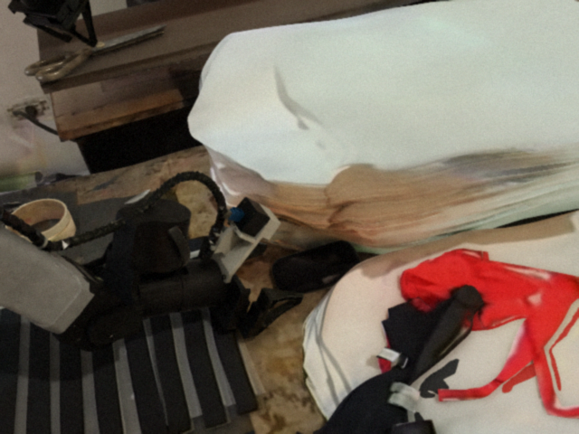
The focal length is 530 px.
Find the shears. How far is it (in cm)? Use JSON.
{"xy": [36, 69], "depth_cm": 83.7}
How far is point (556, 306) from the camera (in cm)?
56.7
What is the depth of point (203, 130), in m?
0.73
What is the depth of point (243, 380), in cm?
59.4
